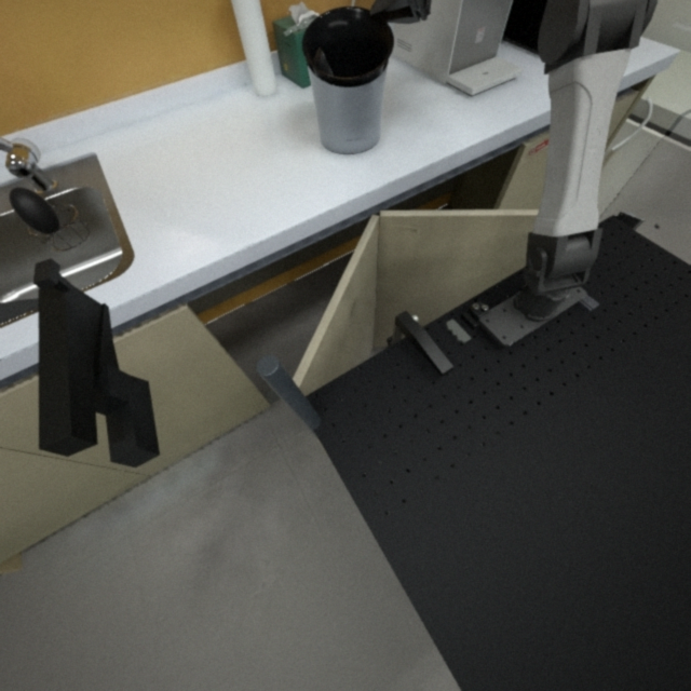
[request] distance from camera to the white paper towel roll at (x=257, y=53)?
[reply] 78.1 cm
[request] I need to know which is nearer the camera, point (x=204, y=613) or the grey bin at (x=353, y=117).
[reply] The grey bin at (x=353, y=117)
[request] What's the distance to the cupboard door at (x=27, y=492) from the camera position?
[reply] 80.8 cm
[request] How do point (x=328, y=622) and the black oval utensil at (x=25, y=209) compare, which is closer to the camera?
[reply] The black oval utensil at (x=25, y=209)
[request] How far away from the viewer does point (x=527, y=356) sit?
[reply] 53.7 cm
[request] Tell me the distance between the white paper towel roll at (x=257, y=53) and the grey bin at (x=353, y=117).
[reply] 38.3 cm
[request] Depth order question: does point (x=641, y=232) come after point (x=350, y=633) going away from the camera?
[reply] Yep
